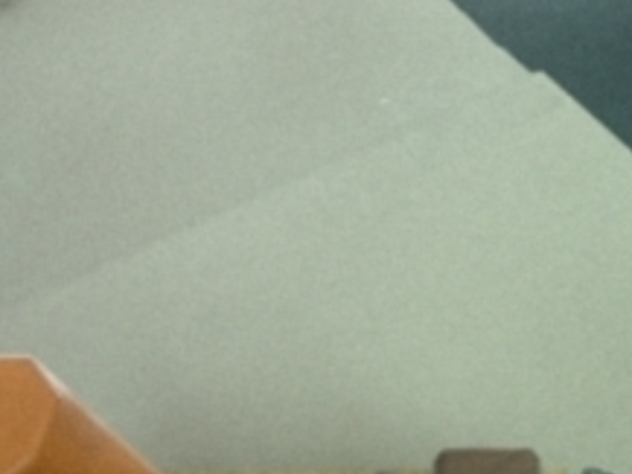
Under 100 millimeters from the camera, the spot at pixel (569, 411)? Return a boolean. false
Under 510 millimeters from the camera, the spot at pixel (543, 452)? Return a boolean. true
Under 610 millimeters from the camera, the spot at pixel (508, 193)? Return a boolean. true
